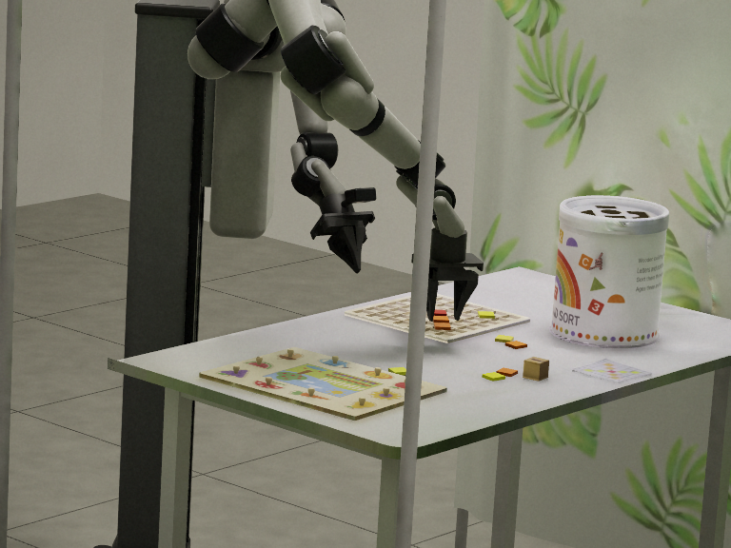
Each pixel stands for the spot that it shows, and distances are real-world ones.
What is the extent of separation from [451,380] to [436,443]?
0.326 m

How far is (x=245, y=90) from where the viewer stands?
4501 mm

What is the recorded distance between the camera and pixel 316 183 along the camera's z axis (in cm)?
486.6

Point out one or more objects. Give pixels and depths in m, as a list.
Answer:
- white round container (596, 268): 4.465 m
- white pattern card (620, 370): 4.363 m
- small wooden cube (531, 369): 4.282 m
- wooden peg puzzle board (339, 397): 4.108 m

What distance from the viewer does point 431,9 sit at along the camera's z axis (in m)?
3.617

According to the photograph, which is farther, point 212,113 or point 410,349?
point 212,113

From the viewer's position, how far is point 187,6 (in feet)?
14.790

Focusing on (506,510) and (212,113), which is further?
(506,510)

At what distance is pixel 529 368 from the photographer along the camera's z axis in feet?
14.054

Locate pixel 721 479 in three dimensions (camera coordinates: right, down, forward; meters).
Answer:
(0.600, 0.345, 4.680)

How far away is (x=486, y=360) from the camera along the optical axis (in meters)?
4.383

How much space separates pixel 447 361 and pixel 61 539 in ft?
5.040

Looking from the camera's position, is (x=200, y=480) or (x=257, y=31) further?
(x=200, y=480)

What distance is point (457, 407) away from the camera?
4.118 meters

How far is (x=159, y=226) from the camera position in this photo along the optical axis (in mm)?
4598

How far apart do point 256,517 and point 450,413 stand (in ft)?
5.996

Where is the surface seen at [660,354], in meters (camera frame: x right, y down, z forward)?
(0.474, 0.129, 4.478)

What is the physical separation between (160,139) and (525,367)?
0.742 m
